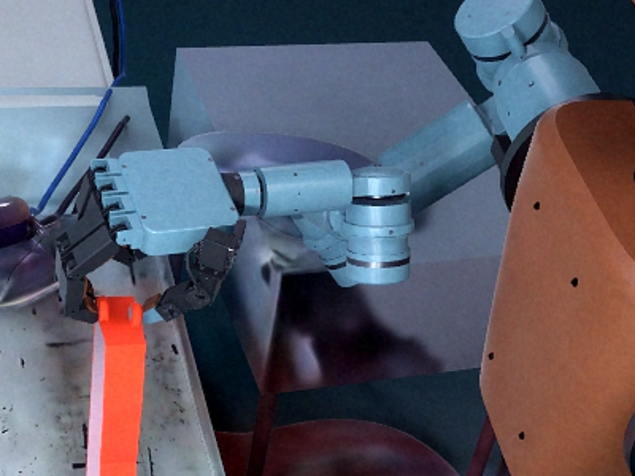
(1) Ranking the dark iron located at (23, 273) and point (548, 351) by distance from the camera, which comes out farther?
Solution: The dark iron located at (23, 273)
(2) Ranking point (478, 127) and point (631, 375) by distance from the camera, which comes out farther?
Solution: Point (478, 127)
(3) Ranking point (280, 470) and the orange fabric strip located at (123, 373) by distance from the camera, which comes out farther?
Solution: Point (280, 470)
(4) Ranking point (253, 324) and point (119, 224) by distance from the camera, which comes out farther?
Solution: Point (253, 324)
